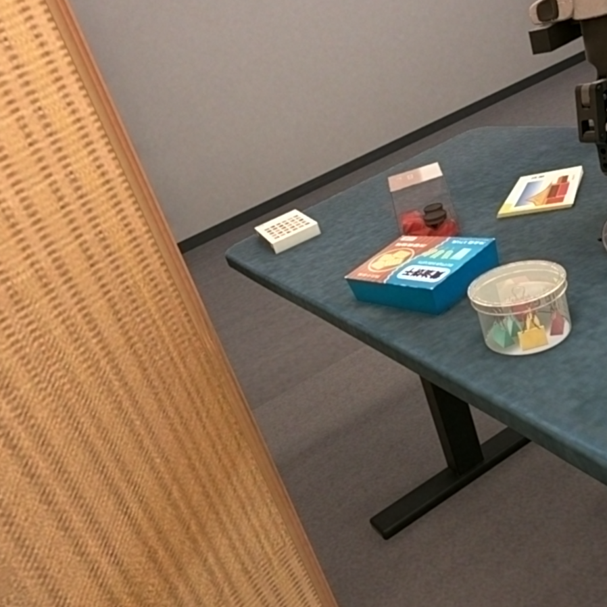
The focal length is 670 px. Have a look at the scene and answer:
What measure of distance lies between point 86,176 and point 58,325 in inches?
7.72

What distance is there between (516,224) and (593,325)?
13.17 inches

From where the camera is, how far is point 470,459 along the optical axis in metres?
1.62

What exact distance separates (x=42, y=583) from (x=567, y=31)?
0.94 m

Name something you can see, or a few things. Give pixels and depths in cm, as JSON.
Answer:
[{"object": "clear plastic jar", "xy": [507, 328], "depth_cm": 67.7}, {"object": "book", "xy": [538, 197], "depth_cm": 104.0}]

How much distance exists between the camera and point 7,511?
0.86 m

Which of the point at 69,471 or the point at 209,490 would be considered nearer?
the point at 69,471

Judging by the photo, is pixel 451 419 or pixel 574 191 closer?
pixel 574 191

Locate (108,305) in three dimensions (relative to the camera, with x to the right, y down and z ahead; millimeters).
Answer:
(-264, 3, 904)

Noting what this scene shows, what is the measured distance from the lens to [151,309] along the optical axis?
3.088 ft

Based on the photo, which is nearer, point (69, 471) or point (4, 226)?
point (4, 226)

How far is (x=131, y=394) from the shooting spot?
94.0cm

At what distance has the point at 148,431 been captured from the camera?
0.96m

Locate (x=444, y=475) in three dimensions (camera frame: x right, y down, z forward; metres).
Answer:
(0.346, 0.423, 1.638)

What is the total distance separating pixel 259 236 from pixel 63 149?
55.9cm

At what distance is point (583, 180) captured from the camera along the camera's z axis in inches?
41.79

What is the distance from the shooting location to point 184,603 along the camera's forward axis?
1.04 meters

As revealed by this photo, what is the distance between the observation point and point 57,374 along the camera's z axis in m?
0.88
